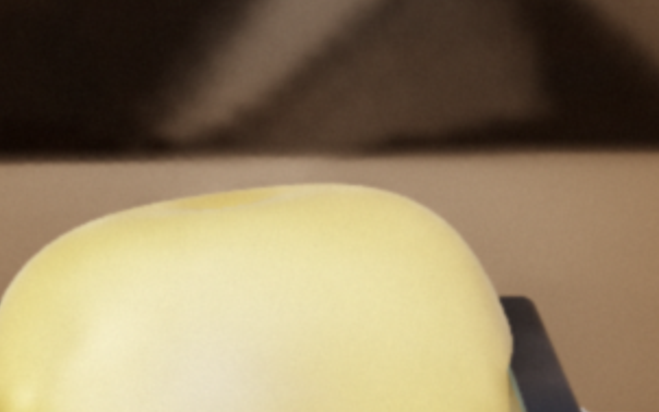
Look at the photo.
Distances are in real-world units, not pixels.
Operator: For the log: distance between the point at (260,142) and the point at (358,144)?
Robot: 16 millimetres.
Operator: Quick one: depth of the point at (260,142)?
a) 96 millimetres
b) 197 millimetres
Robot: b
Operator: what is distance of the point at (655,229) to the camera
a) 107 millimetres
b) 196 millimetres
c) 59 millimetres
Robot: b
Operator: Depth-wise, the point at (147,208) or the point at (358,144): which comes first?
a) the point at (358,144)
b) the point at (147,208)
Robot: b
